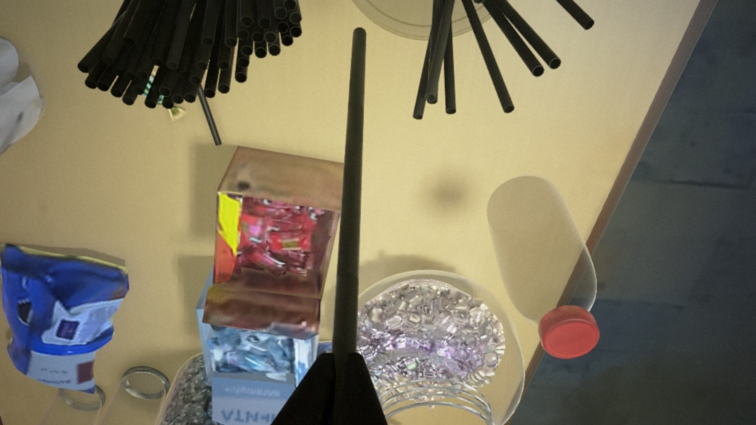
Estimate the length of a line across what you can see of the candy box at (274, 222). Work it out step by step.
Physical size ≈ 15.7 cm
Opposite edges: (257, 331), (286, 153)
Size in pixels = √((286 - 257)² + (331 - 153)²) = 180 px
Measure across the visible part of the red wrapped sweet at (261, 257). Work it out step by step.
Physical size ≈ 3.8 cm
Opposite edges: (249, 249), (283, 272)
Size in pixels = √((283 - 249)² + (272 - 249)²) = 41 px
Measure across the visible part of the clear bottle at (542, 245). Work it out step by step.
Physical size ≈ 6.9 cm
Opposite edges: (496, 259), (581, 235)
Size in pixels = √((581 - 496)² + (259 - 235)²) = 88 px
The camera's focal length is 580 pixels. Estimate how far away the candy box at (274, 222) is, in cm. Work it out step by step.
Distance from the camera = focal length × physical size / size in pixels = 580 × 15.7 / 180 = 50.6 cm
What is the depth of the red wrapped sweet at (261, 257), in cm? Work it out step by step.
Distance from the camera = focal length × physical size / size in pixels = 580 × 3.8 / 41 = 53.8 cm
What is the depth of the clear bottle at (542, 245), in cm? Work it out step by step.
Distance from the camera = focal length × physical size / size in pixels = 580 × 6.9 / 88 = 45.5 cm
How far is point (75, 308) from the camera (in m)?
0.552
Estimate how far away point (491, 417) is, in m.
0.488
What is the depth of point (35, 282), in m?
0.563
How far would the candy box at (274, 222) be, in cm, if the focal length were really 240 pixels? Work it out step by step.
Distance from the camera = focal length × physical size / size in pixels = 240 × 15.7 / 180 = 20.9 cm
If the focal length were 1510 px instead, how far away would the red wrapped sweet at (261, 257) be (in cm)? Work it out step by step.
Distance from the camera = focal length × physical size / size in pixels = 1510 × 3.8 / 41 = 140.0 cm
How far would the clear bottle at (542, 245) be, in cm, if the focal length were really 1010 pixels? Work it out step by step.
Distance from the camera = focal length × physical size / size in pixels = 1010 × 6.9 / 88 = 79.2 cm
